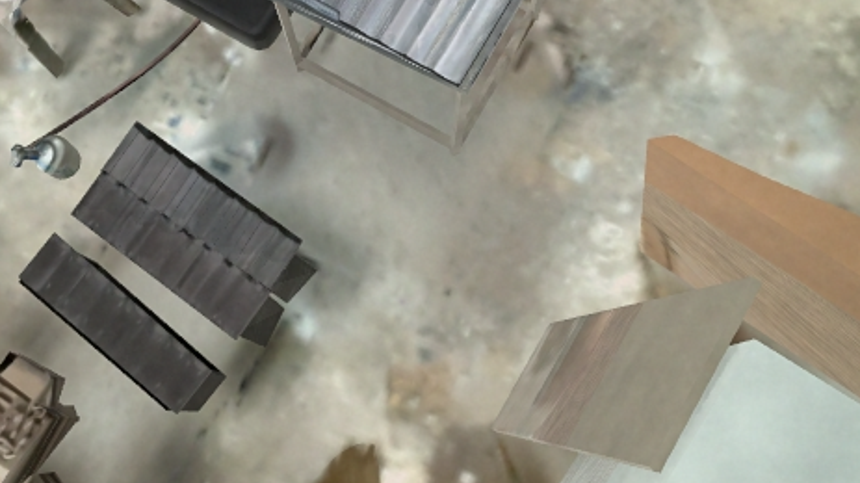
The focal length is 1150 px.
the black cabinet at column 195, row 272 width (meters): 0.13
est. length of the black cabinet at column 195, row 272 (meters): 0.58
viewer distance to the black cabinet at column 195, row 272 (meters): 2.59
